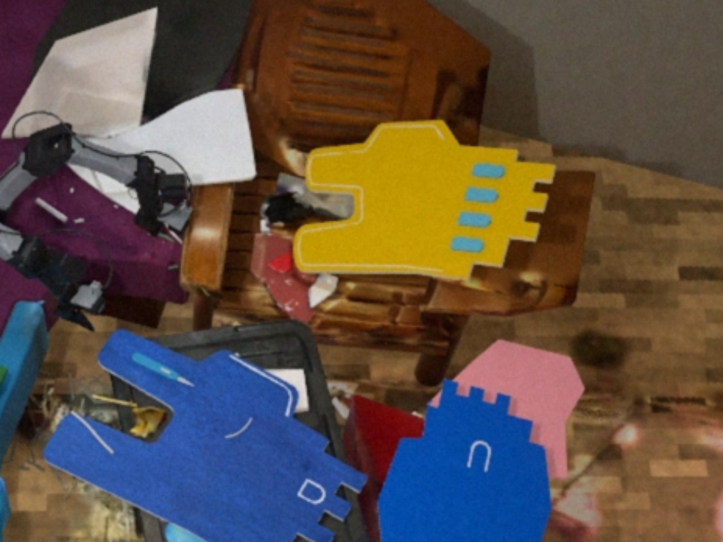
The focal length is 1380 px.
Prompt: Depth to the large off-white sheet @ x=112, y=56, please. In m, please. Answer in a sentence.
Response: Measured from the camera, the large off-white sheet @ x=112, y=56 is 3.82 meters away.

Prompt: What's the length of the vector from the blue foam cutout @ x=452, y=497 to the large off-white sheet @ x=112, y=56? In m, please. Answer in a sentence.
Response: The blue foam cutout @ x=452, y=497 and the large off-white sheet @ x=112, y=56 are 1.53 meters apart.

Prompt: depth of the yellow foam cutout @ x=426, y=214
In m, please. Answer in a sentence.
Response: Along the camera's viewing axis, the yellow foam cutout @ x=426, y=214 is 3.64 meters out.

Prompt: Of the blue foam cutout @ x=452, y=497 and the spot at pixel x=153, y=3, which is a longer way from the camera? Answer in a sentence.
Response: When the blue foam cutout @ x=452, y=497 and the spot at pixel x=153, y=3 are compared by camera distance, the farther is the spot at pixel x=153, y=3.

Prompt: How far is the spot at pixel x=165, y=390 from me, looking through this camera? In m, please. Use a full sentence.
Response: The distance between the camera and the spot at pixel x=165, y=390 comes out to 3.41 meters.

